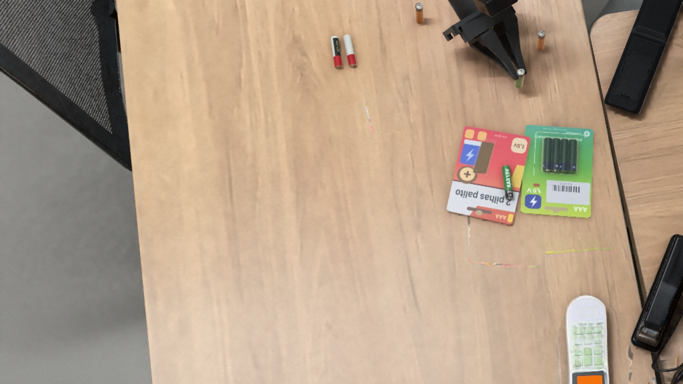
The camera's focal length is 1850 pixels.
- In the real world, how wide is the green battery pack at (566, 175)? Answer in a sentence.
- The breadth of the green battery pack at (566, 175) is about 9 centimeters.
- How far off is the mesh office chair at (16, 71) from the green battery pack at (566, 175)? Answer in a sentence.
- The actual distance between the green battery pack at (566, 175) and the mesh office chair at (16, 71) is close to 71 centimeters.
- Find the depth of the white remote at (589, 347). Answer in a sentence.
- In camera coordinates, the white remote at (589, 347) has a depth of 226 centimeters.
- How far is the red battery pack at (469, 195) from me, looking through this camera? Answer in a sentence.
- The z-distance from the camera to the red battery pack at (469, 195) is 236 centimeters.
